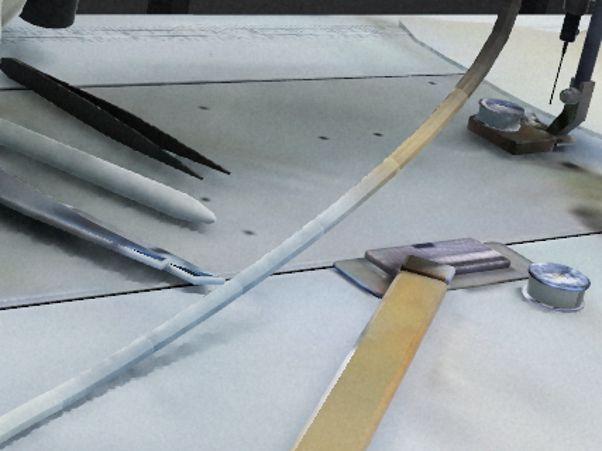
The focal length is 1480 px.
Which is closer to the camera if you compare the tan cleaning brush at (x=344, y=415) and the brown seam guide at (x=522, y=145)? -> Of the tan cleaning brush at (x=344, y=415) and the brown seam guide at (x=522, y=145), the one in front from the camera's view is the tan cleaning brush.
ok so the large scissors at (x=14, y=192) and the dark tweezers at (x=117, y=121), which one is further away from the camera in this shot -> Between the large scissors at (x=14, y=192) and the dark tweezers at (x=117, y=121), the more distant from the lens is the dark tweezers.
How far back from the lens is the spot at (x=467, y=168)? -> The spot at (x=467, y=168) is at a depth of 622 mm.
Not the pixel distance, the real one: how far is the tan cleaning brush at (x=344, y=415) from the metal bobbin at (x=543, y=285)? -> The vector from the tan cleaning brush at (x=344, y=415) to the metal bobbin at (x=543, y=285) has a length of 130 mm.
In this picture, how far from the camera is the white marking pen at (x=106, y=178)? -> The distance between the lens and the white marking pen at (x=106, y=178) is 519 mm.
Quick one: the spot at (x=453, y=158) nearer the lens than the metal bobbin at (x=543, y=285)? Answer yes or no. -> No.
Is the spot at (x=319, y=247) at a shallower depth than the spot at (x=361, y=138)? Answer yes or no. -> Yes.
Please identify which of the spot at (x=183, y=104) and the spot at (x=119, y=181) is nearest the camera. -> Comparing the spot at (x=183, y=104) with the spot at (x=119, y=181), the nearer to the camera is the spot at (x=119, y=181).
